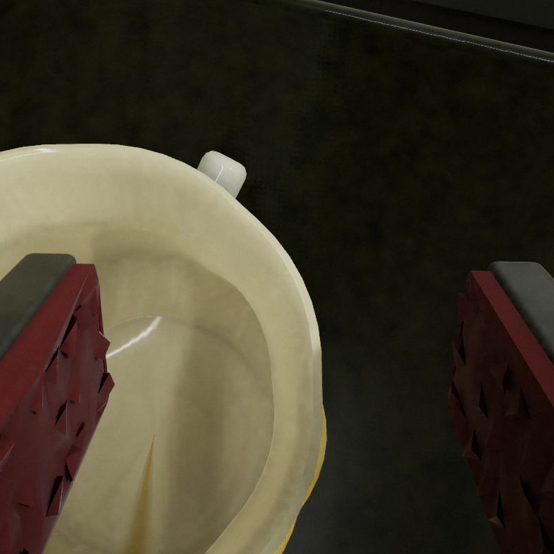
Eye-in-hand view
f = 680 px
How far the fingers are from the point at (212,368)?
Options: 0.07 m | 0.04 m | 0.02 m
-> 0.07 m
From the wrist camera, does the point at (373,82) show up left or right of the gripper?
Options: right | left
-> right
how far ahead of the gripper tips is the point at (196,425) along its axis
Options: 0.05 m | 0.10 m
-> 0.05 m
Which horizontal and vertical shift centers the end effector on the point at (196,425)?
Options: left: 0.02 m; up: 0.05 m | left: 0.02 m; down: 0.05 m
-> left: 0.02 m; down: 0.05 m
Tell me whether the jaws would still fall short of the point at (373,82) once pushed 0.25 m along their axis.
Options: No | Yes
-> No
